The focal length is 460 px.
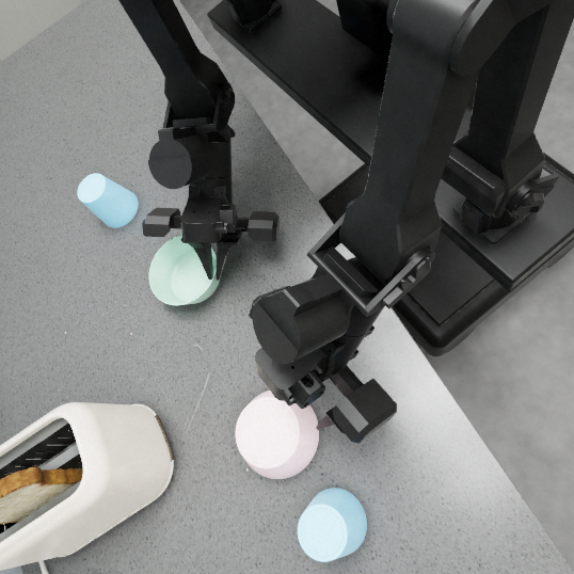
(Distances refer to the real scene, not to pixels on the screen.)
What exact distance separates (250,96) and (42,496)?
1.70 meters

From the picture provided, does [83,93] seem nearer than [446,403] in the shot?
No

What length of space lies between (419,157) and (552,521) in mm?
1251

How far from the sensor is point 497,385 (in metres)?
1.29

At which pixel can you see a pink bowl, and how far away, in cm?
[287,449], 57.5 cm

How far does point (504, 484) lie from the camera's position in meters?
0.54

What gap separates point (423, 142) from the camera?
0.878ft

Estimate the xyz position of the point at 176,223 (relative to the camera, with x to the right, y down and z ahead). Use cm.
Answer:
(-15.7, -9.1, 65.6)

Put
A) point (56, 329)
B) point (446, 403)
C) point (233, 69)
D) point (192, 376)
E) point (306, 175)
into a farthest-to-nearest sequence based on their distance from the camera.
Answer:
point (233, 69) > point (306, 175) > point (56, 329) > point (192, 376) > point (446, 403)

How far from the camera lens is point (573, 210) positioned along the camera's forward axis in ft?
1.67

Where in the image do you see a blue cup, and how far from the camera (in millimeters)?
[328, 523], 506 millimeters

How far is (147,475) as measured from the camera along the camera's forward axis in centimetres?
59.9

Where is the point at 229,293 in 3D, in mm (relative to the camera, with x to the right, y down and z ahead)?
(-89, 11, 718)

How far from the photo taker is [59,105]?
3.221 feet

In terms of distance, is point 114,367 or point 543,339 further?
point 543,339

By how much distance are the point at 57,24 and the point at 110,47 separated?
20.7cm

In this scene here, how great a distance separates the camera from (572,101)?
147.7cm

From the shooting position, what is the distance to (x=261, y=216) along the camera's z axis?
0.65m

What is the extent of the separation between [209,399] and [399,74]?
21.12 inches
